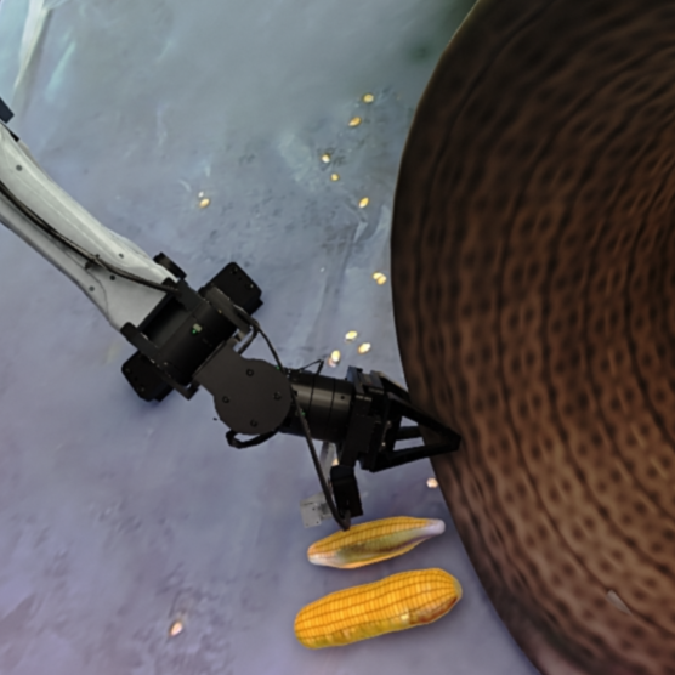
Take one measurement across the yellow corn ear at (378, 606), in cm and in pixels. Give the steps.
True size ≈ 16.5 cm
Edges: (293, 628), (460, 586)
Size in the image = √((460 − 293)² + (628 − 586)²) = 172 px
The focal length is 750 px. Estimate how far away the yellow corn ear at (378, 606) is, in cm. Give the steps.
Distance from the camera = focal length × true size / size in the image = 750 × 16.5 / 172 = 71.9 cm
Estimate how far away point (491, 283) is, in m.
0.58
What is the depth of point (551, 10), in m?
0.36
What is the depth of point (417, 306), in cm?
58.7
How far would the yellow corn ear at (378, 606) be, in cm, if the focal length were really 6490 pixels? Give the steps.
Distance from the camera = focal length × true size / size in the image = 6490 × 16.5 / 172 = 622.6 cm
